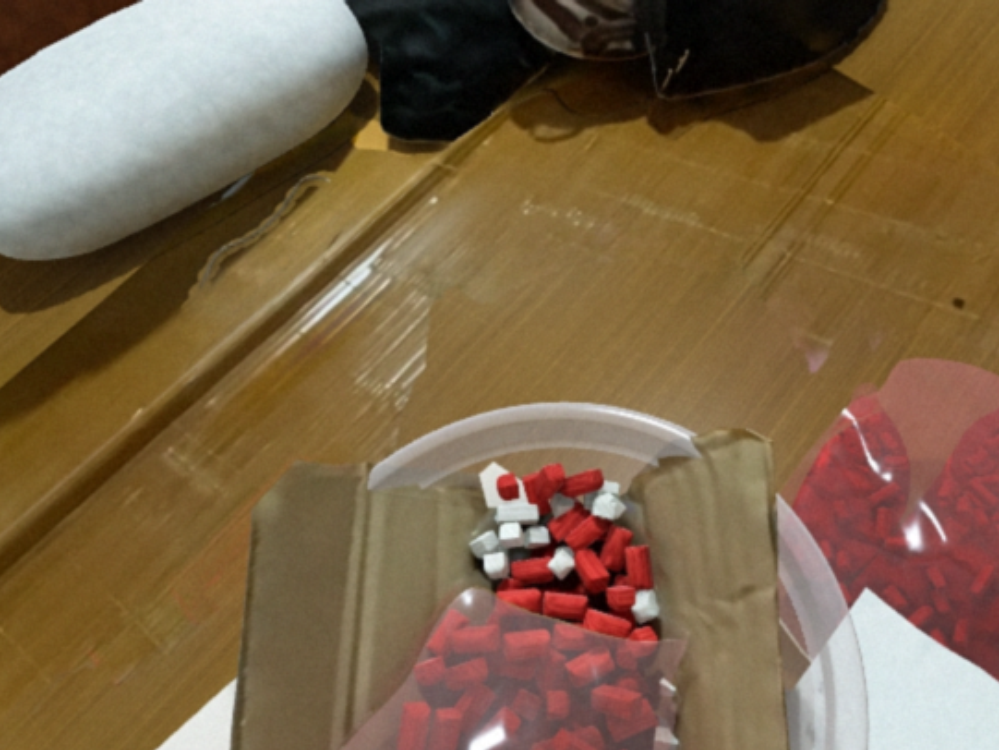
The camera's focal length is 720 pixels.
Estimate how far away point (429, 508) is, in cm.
27.0
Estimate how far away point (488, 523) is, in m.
0.276
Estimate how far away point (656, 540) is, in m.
0.259
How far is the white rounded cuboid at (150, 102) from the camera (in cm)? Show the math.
True span ≈ 28.7 cm
Opposite edges: (108, 16), (199, 199)
Span in the image = √((199 − 108)² + (199 − 16)²) = 204 px
Depth = focal length × true span / span in the image = 720 × 28.7 / 204 = 101.3 cm
